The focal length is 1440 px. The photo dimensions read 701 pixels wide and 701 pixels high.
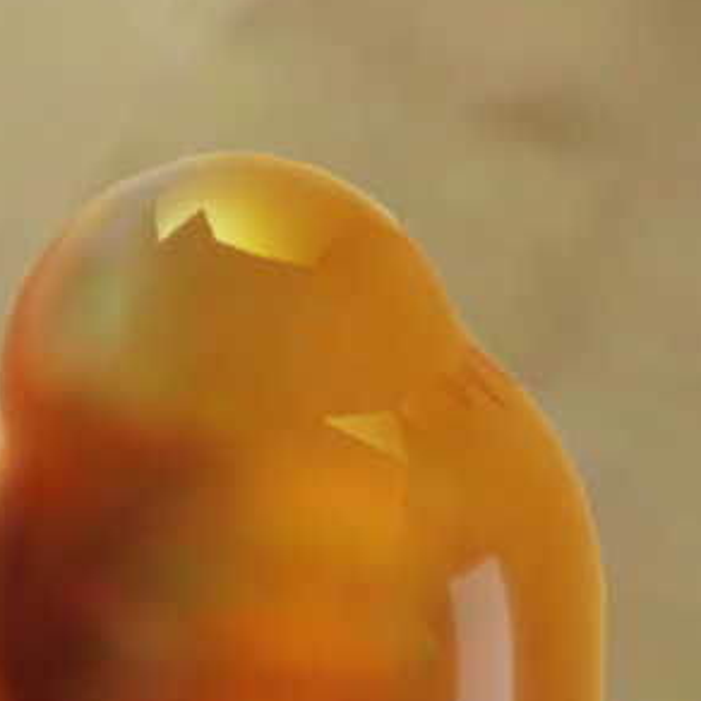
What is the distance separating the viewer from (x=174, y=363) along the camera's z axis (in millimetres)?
42

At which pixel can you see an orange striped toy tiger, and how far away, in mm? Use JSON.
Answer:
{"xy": [265, 594], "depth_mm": 40}

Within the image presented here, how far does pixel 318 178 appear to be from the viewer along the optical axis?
4.8 centimetres

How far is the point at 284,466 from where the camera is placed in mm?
42

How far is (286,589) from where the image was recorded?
0.04 metres

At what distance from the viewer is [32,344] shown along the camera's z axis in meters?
0.04

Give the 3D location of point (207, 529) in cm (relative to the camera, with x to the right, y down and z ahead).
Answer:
(-0.4, 0.5, 4.1)

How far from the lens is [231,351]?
1.66 inches

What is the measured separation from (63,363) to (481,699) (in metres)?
0.02

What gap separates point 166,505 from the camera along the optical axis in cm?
4.2

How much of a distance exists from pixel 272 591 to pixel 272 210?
0.039 feet

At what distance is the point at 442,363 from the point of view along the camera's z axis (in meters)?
0.05

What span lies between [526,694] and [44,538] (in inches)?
0.62

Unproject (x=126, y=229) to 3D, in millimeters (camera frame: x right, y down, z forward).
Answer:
(-7, -4, 45)
